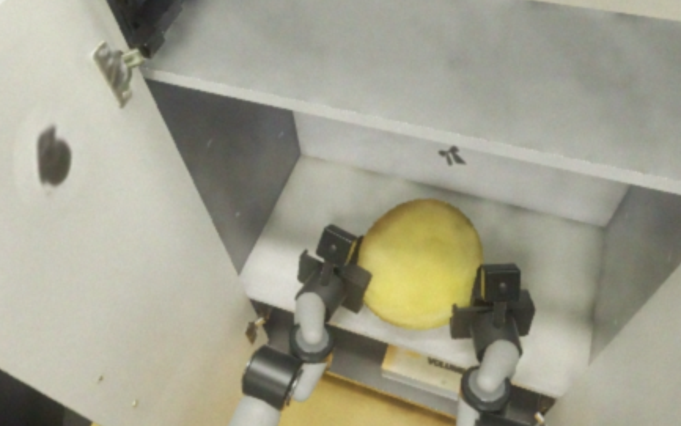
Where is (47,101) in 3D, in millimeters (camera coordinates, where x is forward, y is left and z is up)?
(410, 217, 83)

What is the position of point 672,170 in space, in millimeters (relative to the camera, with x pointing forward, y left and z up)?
(415, -240, 31)

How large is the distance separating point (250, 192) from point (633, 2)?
0.649 metres

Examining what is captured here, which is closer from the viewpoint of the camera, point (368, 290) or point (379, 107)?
point (379, 107)

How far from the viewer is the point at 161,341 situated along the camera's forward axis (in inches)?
26.43

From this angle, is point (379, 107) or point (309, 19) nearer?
point (379, 107)

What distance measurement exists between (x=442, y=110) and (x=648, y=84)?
0.549 feet

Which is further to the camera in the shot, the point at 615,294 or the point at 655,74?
the point at 615,294

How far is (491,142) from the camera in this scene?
44.3cm

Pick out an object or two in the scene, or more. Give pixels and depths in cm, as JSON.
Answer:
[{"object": "yellow rounded cushion", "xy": [408, 279], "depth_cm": 75.2}]

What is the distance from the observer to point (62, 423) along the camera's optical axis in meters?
1.855

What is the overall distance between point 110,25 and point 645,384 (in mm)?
526

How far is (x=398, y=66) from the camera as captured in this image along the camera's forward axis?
0.496m

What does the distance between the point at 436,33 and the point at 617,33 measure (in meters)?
0.156

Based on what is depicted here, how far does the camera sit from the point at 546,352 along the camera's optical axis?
0.803 metres

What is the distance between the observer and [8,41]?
366 millimetres

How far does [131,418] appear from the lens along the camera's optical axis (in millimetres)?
655

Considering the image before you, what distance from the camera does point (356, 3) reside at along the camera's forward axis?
0.548 metres
